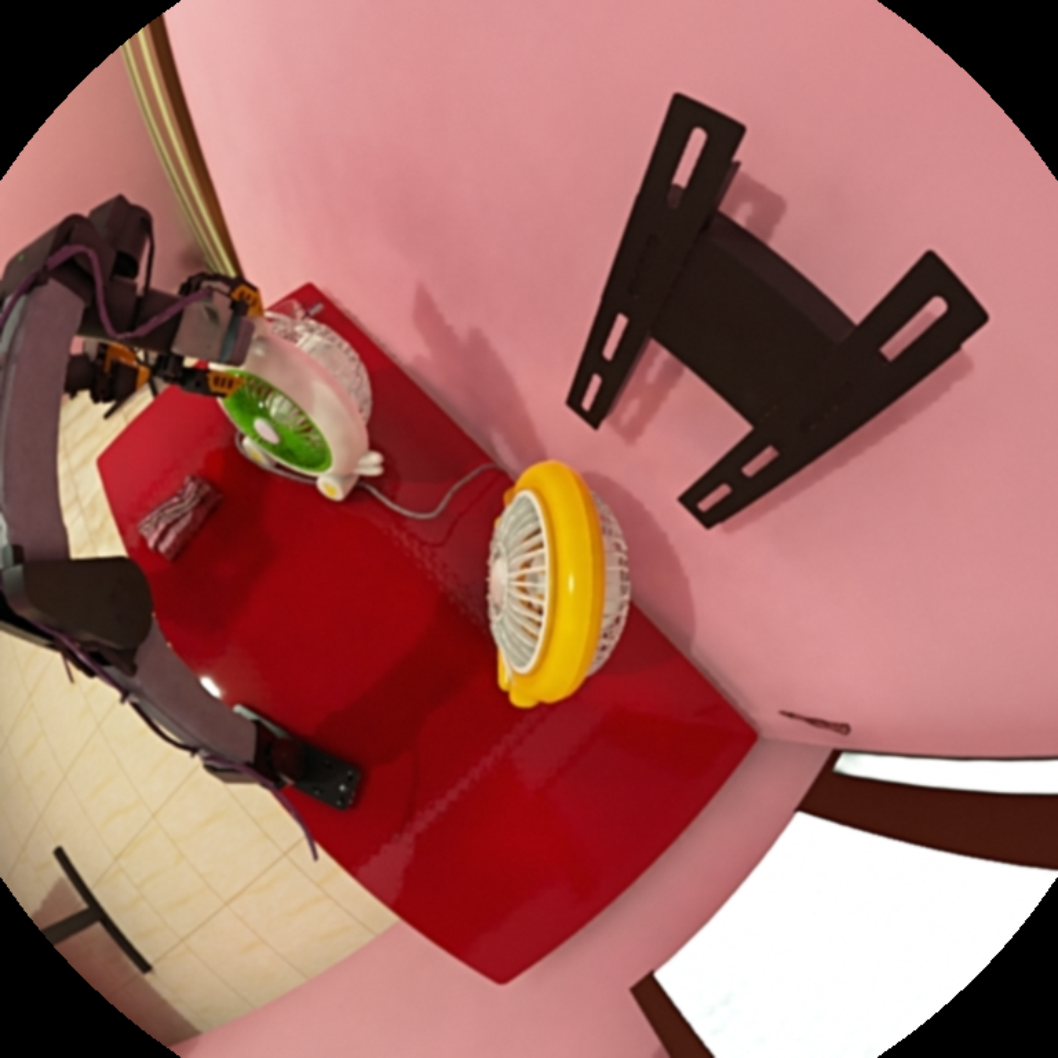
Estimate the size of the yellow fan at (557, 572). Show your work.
Actual size ≈ 20.9 cm
Edges: (549, 461), (566, 696)
Size in pixels = √((566 - 549)² + (696 - 461)²) = 236 px
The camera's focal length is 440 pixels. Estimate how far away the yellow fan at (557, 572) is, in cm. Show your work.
Depth = focal length · actual size / size in pixels = 440 · 20.9 / 236 = 39.0 cm
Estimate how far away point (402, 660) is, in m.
0.538
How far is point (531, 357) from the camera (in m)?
0.418
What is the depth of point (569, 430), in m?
0.461
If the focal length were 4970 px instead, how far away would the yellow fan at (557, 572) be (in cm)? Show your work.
Depth = focal length · actual size / size in pixels = 4970 · 20.9 / 236 = 440.1 cm
